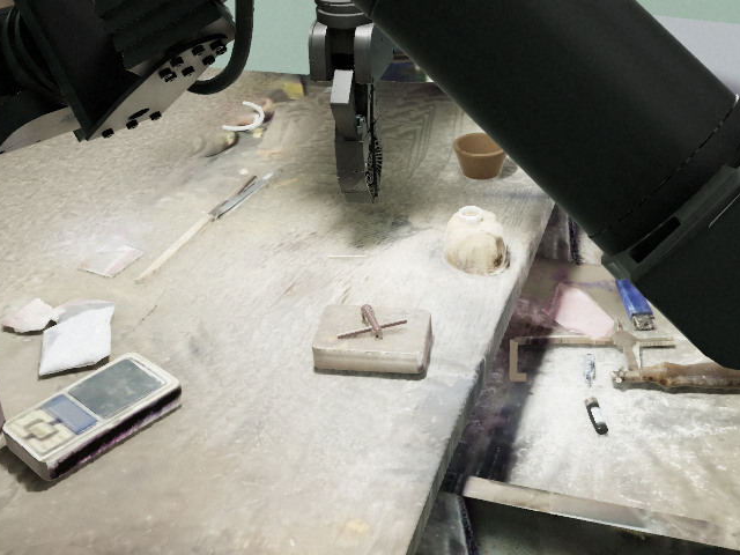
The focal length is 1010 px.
distance from camera to the spot at 353,115 (inches): 33
camera range gap the pink paper scrap located at 565,312 over the pocket digital scale located at 74,413 (inches): 12
camera range to the spot at 495,2 (inches): 14
camera-to-spot at 90,41 distance (inches): 18
the spot at 641,393 camera distance (inches): 35
line length the pink paper scrap located at 565,312 to the pocket digital scale located at 74,413 (inches): 20
the spot at 46,315 observed depth (inches): 33
